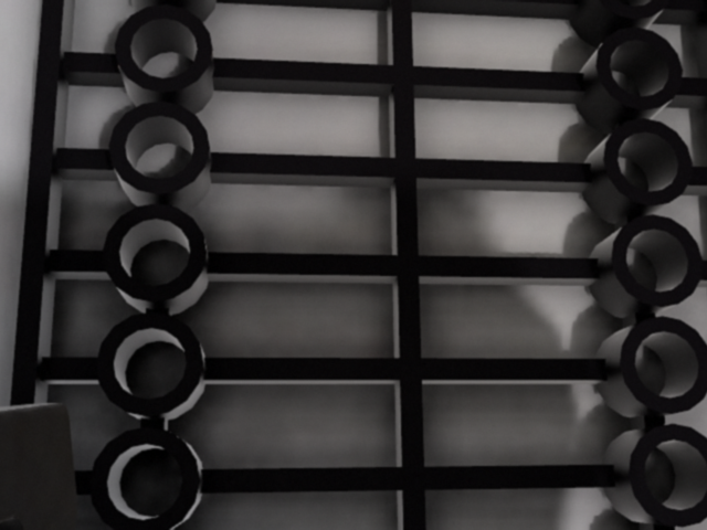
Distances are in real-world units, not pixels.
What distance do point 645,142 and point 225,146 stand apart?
0.208 feet

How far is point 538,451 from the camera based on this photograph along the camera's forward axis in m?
0.131

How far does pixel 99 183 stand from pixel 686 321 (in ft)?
0.298

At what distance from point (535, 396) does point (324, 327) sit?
33mm

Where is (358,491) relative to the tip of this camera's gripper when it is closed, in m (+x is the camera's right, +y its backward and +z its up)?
(-0.005, -0.027, -0.010)

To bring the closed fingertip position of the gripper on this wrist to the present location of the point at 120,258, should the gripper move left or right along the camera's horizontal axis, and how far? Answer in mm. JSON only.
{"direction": "left", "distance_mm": 37}

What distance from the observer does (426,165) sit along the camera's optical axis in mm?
133

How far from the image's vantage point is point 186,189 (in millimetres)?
124

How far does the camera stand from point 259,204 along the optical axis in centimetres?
13.5

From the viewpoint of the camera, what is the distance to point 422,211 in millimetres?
137

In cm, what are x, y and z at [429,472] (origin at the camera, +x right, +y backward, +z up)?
(1.0, -12.3, -2.8)

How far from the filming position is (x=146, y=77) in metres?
0.126

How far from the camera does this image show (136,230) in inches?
4.85

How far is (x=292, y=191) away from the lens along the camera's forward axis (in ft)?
0.446

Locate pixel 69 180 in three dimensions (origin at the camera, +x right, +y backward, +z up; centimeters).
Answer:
(-4.2, -13.3, 1.2)

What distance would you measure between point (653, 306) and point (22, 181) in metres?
0.092

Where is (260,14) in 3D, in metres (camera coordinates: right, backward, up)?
(-0.015, -0.142, 0.039)

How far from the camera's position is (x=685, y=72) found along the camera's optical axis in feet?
0.485

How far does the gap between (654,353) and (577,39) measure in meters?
0.052

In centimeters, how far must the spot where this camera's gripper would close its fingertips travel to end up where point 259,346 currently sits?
3.8

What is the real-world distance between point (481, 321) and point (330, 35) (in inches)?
2.00
